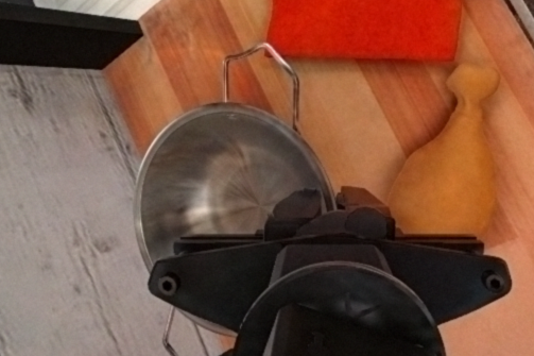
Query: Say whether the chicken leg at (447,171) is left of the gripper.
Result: nope
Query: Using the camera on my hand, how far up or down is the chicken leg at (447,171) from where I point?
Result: up: 2 centimeters
